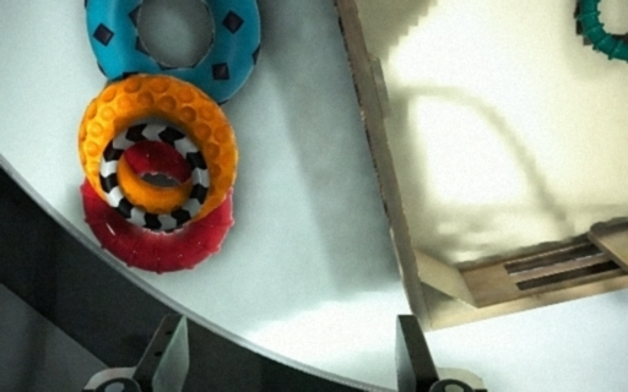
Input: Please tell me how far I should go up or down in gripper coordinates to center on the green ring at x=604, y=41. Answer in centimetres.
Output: Up: 9.9 cm
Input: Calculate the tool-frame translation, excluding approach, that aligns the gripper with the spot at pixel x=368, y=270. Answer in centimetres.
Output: Right: 4.6 cm, then down: 5.3 cm
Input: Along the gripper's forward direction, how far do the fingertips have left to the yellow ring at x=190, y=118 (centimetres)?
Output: About 10.8 cm
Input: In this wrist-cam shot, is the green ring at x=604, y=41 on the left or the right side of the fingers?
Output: Right
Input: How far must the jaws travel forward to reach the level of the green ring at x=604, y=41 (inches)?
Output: About 5.0 in
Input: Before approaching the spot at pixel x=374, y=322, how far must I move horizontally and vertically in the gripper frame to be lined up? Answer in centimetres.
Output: Right: 5.1 cm, then down: 9.5 cm
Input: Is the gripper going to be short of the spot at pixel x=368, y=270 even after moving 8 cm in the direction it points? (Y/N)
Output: Y
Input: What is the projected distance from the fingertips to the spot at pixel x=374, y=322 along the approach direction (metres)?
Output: About 0.161 m
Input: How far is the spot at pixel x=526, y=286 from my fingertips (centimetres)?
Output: About 18.9 cm
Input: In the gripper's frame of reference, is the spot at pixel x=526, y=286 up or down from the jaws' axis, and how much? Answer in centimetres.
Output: Down: 4.5 cm
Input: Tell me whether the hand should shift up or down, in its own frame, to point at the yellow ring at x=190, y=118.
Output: Up
